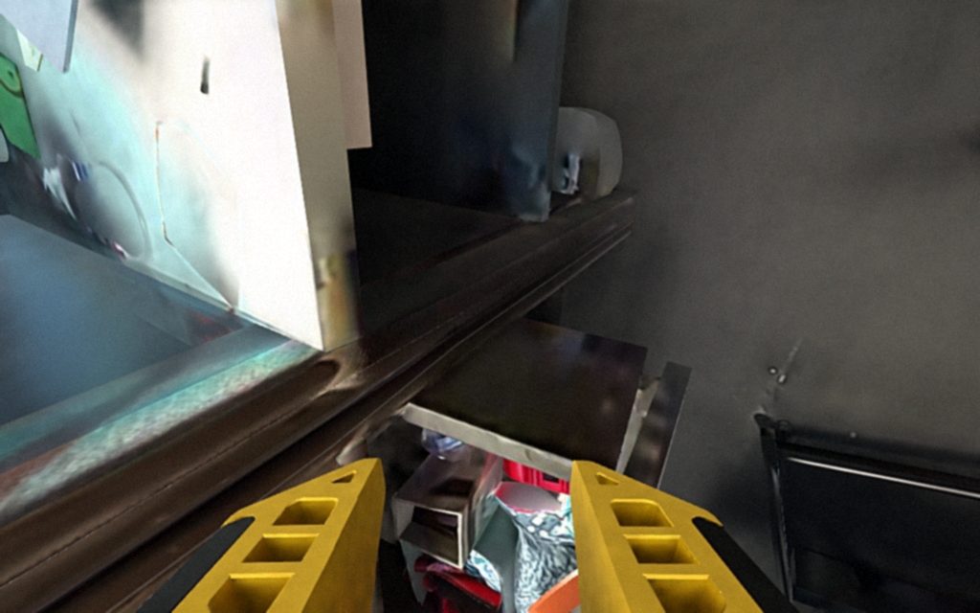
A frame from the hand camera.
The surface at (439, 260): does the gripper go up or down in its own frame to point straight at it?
Down.
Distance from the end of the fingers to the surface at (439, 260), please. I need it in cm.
26 cm.
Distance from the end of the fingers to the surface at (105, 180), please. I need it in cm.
32 cm.
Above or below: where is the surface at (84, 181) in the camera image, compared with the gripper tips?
Above.
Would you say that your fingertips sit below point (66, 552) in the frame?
No.
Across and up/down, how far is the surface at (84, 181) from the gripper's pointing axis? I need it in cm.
Left by 28 cm, up by 4 cm.
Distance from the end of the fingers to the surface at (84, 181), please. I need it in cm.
36 cm.
